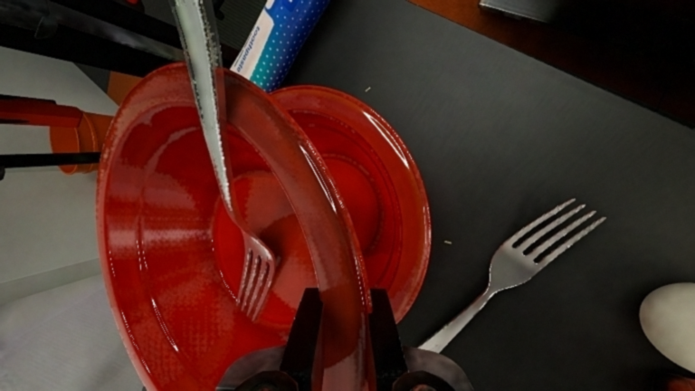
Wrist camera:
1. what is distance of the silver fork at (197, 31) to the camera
The camera is 7.0 cm from the silver fork at (197, 31).
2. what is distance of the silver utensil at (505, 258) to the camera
The camera is 17.1 cm from the silver utensil at (505, 258).
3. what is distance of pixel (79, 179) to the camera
The camera is 143.7 cm from pixel (79, 179).
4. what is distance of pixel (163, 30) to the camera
The camera is 35.5 cm from pixel (163, 30).
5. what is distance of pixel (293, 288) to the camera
The camera is 15.0 cm from pixel (293, 288).
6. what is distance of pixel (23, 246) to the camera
The camera is 103.8 cm from pixel (23, 246).
